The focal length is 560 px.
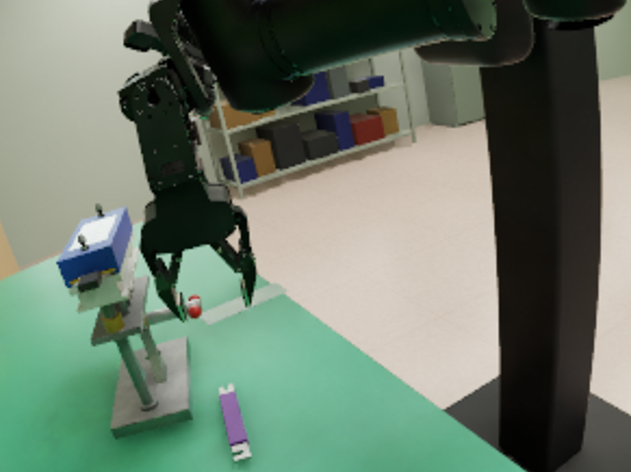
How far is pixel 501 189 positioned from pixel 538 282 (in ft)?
0.584

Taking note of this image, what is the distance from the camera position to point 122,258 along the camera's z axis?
575 mm

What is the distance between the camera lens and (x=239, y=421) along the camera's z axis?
0.574 meters

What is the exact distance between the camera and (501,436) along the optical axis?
117.7 centimetres

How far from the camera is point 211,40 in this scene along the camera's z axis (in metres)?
0.416

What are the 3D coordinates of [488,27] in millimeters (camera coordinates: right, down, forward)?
(116, -144, 348)

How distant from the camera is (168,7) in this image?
38.8 centimetres

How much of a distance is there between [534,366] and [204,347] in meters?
0.645

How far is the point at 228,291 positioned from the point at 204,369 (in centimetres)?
22.6

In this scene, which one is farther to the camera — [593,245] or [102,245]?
[593,245]

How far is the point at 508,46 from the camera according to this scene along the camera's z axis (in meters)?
0.692

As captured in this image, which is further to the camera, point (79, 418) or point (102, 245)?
point (79, 418)

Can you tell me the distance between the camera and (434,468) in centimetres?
47.2

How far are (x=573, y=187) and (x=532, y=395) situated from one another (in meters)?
0.446

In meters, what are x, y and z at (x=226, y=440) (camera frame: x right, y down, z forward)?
(-0.097, 0.220, 0.566)

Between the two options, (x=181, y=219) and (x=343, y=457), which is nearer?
(x=181, y=219)

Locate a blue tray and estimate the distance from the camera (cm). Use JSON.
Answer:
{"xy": [111, 230], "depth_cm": 58.6}

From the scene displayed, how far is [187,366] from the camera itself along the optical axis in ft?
2.256

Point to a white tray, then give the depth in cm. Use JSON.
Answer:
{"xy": [120, 286], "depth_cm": 56.3}
